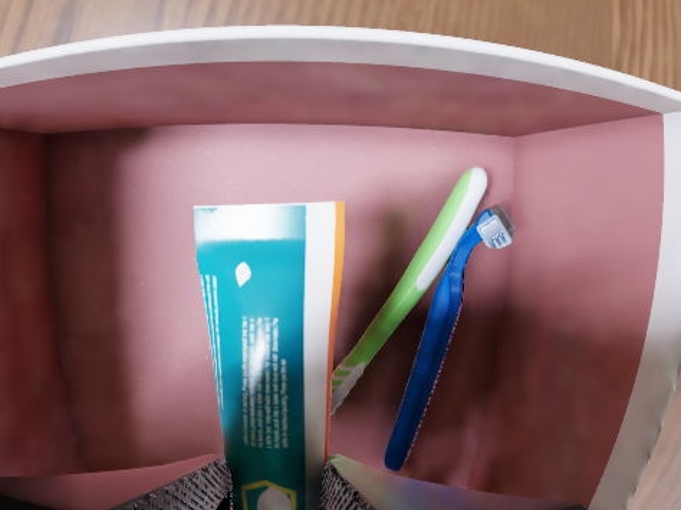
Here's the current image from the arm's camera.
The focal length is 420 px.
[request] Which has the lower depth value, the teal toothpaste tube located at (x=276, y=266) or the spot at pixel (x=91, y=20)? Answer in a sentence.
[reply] When the teal toothpaste tube located at (x=276, y=266) and the spot at pixel (x=91, y=20) are compared by distance to the camera, the closer is the teal toothpaste tube located at (x=276, y=266).
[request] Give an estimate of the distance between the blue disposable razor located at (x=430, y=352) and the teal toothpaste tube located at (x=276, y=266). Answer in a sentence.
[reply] In the real scene, the blue disposable razor located at (x=430, y=352) and the teal toothpaste tube located at (x=276, y=266) are separated by 8.1cm, point to point.
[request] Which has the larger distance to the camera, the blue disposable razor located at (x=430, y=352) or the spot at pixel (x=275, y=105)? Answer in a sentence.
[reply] Depth comparison of the blue disposable razor located at (x=430, y=352) and the spot at pixel (x=275, y=105): the farther is the blue disposable razor located at (x=430, y=352).
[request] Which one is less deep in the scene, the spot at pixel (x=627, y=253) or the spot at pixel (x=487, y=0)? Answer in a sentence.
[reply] Of the spot at pixel (x=487, y=0) and the spot at pixel (x=627, y=253), the one nearer the lens is the spot at pixel (x=627, y=253).
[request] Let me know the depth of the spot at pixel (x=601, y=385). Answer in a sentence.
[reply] In this image, the depth of the spot at pixel (x=601, y=385) is roughly 9.8cm.
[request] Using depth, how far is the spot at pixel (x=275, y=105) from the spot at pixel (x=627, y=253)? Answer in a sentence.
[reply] The actual distance between the spot at pixel (x=275, y=105) and the spot at pixel (x=627, y=253) is close to 10.0cm.
